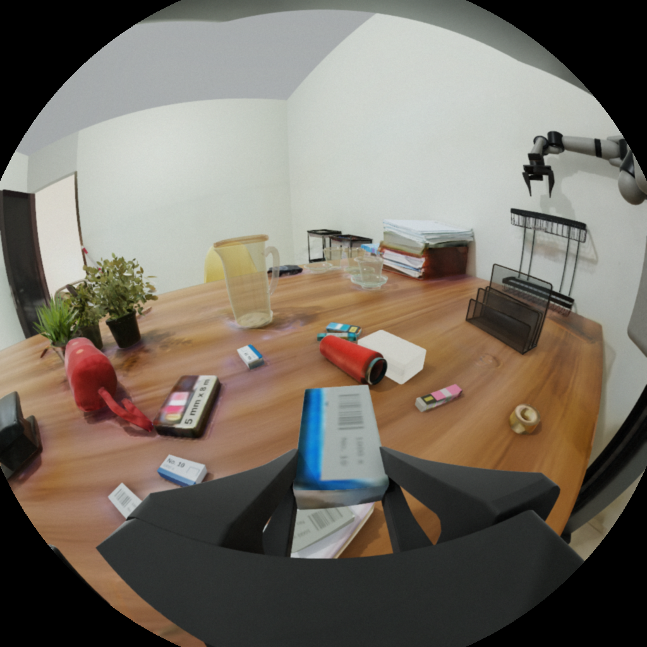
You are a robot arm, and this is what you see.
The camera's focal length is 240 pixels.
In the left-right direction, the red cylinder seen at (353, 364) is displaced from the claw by 4 cm right.
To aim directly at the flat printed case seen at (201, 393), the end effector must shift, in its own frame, down.
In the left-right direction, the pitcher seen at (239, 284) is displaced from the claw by 18 cm left.
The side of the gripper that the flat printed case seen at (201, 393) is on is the left.
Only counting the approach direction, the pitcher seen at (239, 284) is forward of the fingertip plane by 39 cm.
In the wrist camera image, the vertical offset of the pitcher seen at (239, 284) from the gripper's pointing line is 13 cm up.
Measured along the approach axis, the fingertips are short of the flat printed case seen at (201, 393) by 21 cm.
